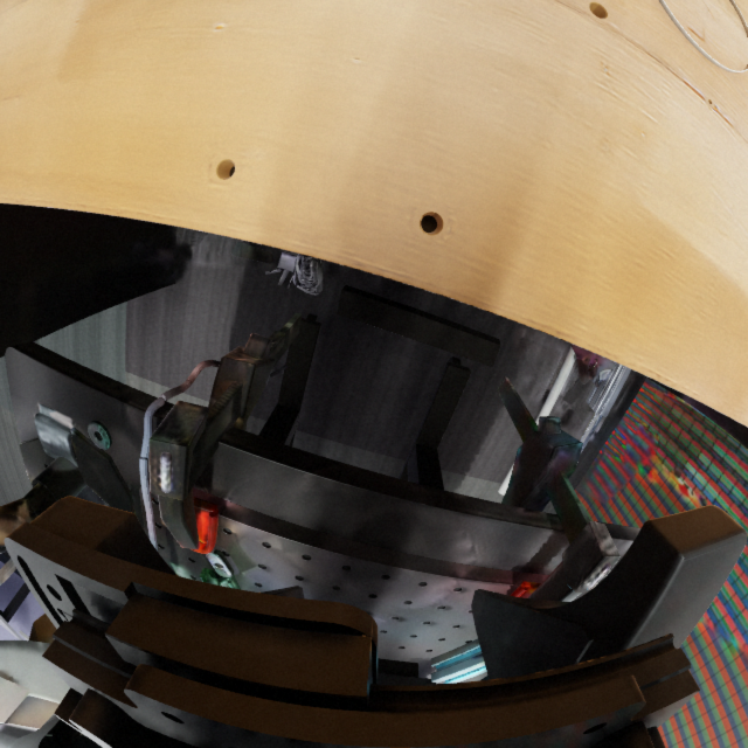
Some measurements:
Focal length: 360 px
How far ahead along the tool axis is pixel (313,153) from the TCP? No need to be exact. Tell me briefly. The approach depth from the fingertips to pixel (313,153) is about 2 centimetres.
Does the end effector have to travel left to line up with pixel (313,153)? yes
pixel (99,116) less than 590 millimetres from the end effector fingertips yes
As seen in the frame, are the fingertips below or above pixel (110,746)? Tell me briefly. The fingertips appear above pixel (110,746) in the frame.
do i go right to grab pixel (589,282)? yes
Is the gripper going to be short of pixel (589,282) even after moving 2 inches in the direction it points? no
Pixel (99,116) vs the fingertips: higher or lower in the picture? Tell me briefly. In the picture, pixel (99,116) appears higher than the fingertips.
